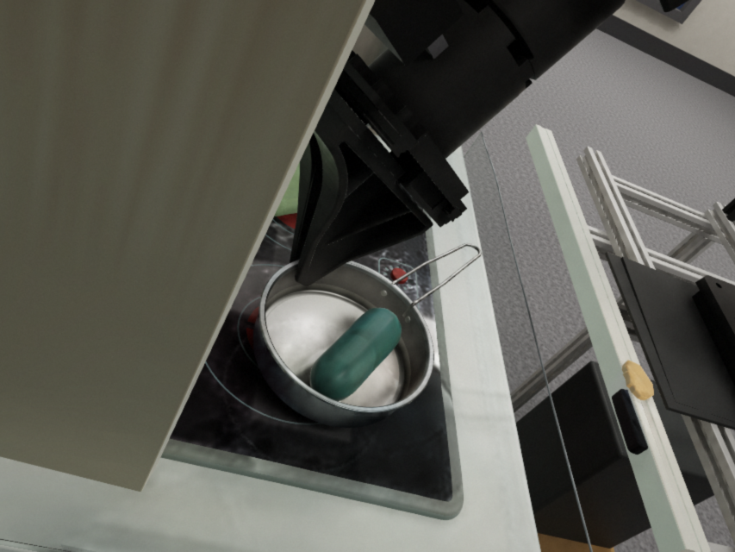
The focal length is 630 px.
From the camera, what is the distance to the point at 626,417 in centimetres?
44.0

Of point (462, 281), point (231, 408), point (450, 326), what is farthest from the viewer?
point (462, 281)

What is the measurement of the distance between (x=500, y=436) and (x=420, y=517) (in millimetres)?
83

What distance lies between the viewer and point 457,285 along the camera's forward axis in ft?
1.49

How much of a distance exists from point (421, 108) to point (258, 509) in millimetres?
192

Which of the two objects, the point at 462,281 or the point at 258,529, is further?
the point at 462,281

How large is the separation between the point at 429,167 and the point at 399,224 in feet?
0.21

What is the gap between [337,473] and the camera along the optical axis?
307 mm

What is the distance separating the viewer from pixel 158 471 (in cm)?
27.3

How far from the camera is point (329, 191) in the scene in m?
0.29

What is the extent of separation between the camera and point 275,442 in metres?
0.30

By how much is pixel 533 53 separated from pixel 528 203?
1.74 metres

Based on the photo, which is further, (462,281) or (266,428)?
(462,281)

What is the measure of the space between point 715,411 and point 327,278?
1.053 feet

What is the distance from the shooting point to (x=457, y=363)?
401mm

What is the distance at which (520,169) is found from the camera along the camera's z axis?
2.09 meters

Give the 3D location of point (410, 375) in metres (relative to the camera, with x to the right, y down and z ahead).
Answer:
(0.024, 0.055, 0.350)

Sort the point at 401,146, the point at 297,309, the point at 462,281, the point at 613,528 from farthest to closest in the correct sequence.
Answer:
1. the point at 613,528
2. the point at 462,281
3. the point at 297,309
4. the point at 401,146

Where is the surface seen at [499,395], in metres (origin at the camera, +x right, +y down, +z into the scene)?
(0.083, 0.075, 0.399)

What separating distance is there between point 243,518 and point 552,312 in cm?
145.4

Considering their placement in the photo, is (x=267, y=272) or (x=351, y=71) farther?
(x=267, y=272)

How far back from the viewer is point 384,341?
332 mm

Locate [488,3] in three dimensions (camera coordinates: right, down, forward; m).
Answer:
(0.052, -0.117, 0.273)
